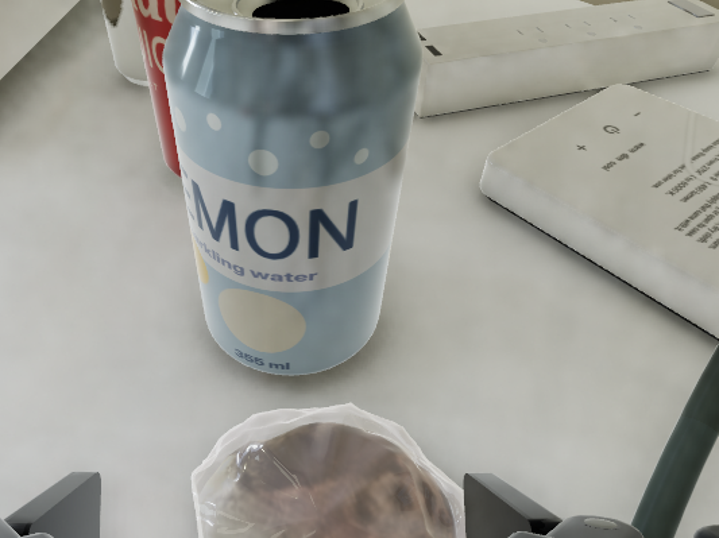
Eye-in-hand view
Vertical end effector aim correction toward point (x=586, y=260) (wrist cam) = up
point (x=586, y=260) along-axis offset from the fingertips = 8.6 centimeters
point (x=667, y=185) approach depth from the jaw tips = 8.5 centimeters
pre-approach gripper alignment for point (x=667, y=185) = right by 16.3 centimeters, up by 10.4 centimeters
required lateral move for point (x=586, y=260) = right
